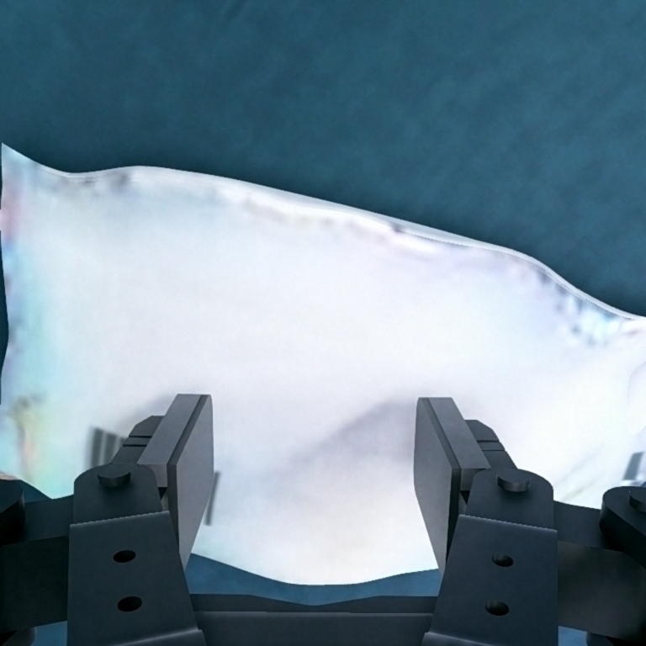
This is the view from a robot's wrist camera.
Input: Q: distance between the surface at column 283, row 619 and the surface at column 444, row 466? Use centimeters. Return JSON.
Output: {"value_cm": 5.1}
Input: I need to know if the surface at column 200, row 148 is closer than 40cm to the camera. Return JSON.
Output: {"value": true}
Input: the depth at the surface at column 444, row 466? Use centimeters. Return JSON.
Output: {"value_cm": 12.5}
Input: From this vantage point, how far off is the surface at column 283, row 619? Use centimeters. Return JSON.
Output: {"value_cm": 8.1}
